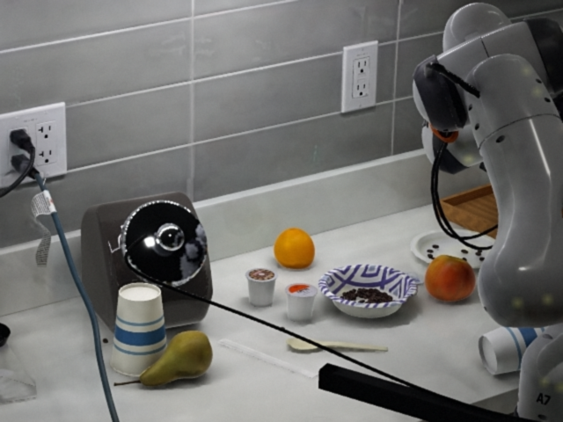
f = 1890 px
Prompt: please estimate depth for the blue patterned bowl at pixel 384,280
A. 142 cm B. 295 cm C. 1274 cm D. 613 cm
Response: B

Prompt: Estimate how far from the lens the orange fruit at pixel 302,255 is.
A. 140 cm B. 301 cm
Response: B

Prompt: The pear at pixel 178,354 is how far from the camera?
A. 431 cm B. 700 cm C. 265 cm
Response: C

